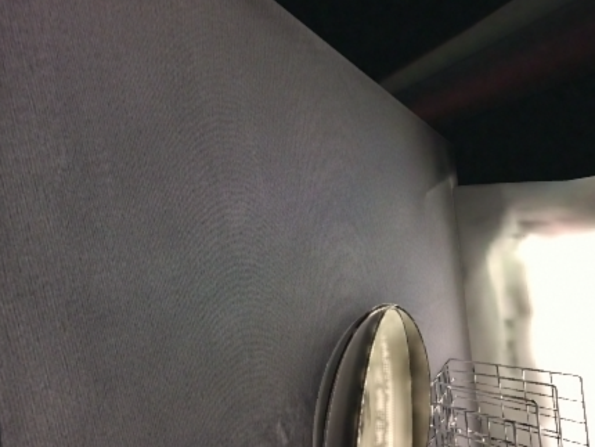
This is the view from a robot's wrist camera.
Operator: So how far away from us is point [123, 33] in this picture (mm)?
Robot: 158
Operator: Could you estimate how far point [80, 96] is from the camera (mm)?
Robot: 139
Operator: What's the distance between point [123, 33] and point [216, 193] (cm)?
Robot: 8.3
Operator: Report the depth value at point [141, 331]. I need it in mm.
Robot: 134
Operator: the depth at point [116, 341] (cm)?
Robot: 12.7
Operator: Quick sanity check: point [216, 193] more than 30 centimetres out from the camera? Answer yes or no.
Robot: no
